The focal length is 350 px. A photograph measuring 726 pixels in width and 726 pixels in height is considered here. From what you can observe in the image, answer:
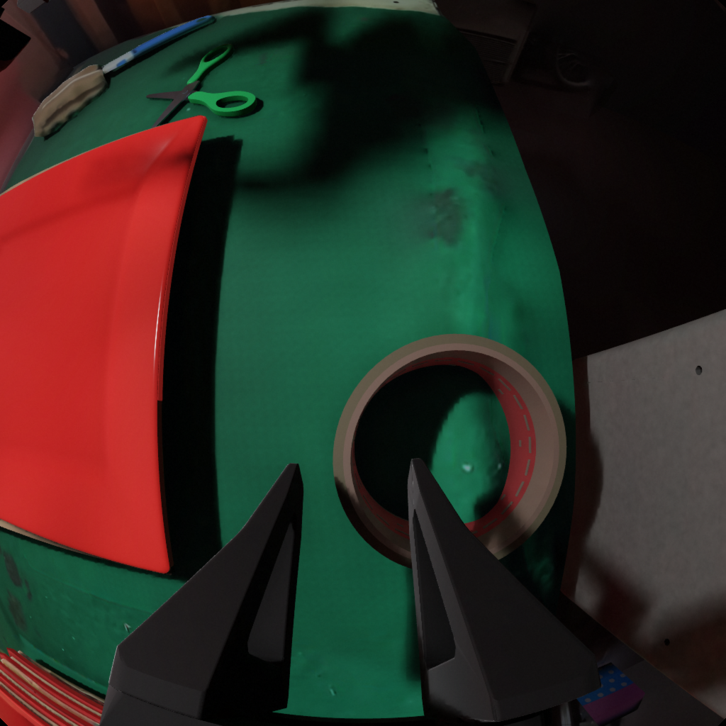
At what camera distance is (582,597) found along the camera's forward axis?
0.553 ft

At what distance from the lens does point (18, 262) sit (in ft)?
0.542

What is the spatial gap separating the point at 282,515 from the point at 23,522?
19.9cm

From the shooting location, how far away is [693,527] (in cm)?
9.5

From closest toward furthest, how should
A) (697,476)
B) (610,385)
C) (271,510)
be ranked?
(271,510)
(697,476)
(610,385)

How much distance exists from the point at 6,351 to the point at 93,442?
0.117 meters

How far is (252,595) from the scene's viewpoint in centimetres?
5.6

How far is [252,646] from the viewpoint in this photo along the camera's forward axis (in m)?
0.074

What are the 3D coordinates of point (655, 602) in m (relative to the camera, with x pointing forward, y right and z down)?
(0.104, 0.150, 0.123)

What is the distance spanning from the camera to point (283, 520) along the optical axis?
82 mm

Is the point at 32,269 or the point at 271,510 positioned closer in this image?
the point at 271,510

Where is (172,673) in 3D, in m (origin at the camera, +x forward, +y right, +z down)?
(0.033, -0.030, 0.048)

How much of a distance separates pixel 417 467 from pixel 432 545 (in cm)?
2.8

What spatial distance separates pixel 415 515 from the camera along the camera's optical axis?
9.4cm

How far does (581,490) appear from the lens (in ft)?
0.647

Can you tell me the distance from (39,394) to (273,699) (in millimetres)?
211

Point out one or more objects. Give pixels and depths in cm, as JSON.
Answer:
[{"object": "brush", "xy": [88, 79], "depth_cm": 18.9}, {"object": "green handled scissors", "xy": [240, 96], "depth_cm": 19.0}]

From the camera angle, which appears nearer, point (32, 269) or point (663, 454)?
point (663, 454)
